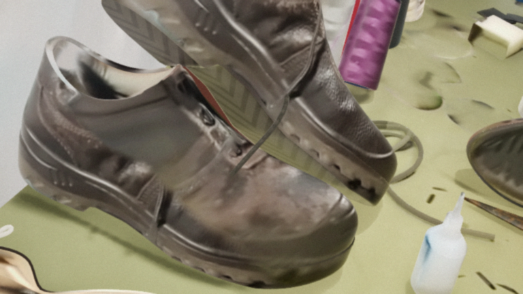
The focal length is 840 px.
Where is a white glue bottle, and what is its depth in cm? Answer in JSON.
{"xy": [449, 250], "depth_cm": 63.1}
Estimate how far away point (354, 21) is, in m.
0.882
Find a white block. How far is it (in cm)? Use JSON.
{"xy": [509, 37], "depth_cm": 101.9}
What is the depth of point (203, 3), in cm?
59.9
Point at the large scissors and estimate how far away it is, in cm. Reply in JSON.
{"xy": [512, 219], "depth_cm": 75.2}
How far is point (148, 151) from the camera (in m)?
0.621
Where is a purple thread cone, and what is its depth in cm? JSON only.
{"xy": [370, 29], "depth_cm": 86.6}
